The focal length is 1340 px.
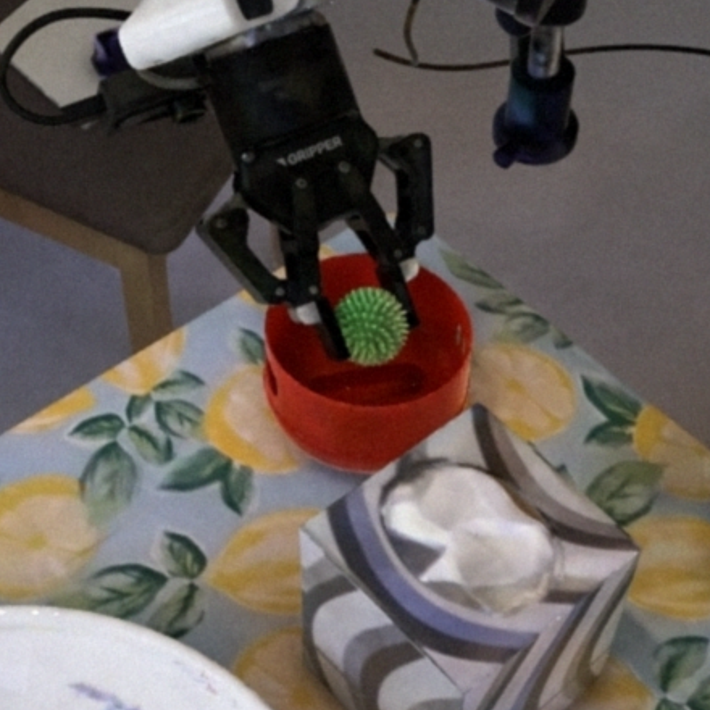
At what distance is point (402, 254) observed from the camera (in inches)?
29.28

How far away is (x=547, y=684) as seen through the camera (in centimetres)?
63.6

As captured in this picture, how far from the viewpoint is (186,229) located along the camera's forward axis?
1.387 meters

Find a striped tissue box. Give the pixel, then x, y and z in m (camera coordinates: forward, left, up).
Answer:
[462, 580], at (0.590, -0.047, -0.099)

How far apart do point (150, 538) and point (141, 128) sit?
0.777 meters

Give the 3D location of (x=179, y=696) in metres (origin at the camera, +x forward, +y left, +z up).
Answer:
(0.633, 0.082, -0.161)

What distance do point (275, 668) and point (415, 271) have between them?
23.0 cm

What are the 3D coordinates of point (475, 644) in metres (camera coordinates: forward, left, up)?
(0.568, -0.051, -0.123)

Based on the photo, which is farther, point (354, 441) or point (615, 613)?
point (354, 441)

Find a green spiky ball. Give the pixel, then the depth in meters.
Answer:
[373,334], 0.739 meters

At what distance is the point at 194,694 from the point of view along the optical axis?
0.630 metres

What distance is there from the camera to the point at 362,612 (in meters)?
0.600

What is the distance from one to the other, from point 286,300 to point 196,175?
71.1cm

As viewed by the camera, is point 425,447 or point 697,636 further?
point 697,636

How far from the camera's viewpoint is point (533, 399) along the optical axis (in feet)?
2.706

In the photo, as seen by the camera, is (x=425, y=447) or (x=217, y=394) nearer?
(x=425, y=447)

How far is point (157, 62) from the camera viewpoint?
65.7cm

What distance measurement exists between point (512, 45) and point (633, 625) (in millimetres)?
330

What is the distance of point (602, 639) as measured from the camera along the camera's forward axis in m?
0.655
